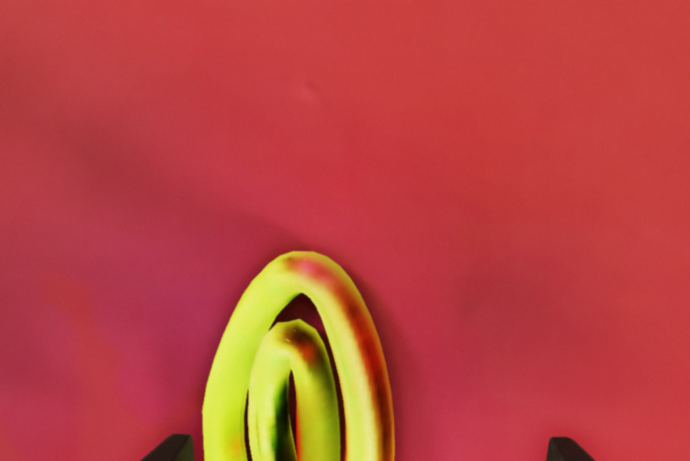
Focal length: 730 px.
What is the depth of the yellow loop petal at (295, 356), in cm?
11.7
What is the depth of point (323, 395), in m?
0.12
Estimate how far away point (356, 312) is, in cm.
11.1
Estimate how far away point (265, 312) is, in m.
0.11
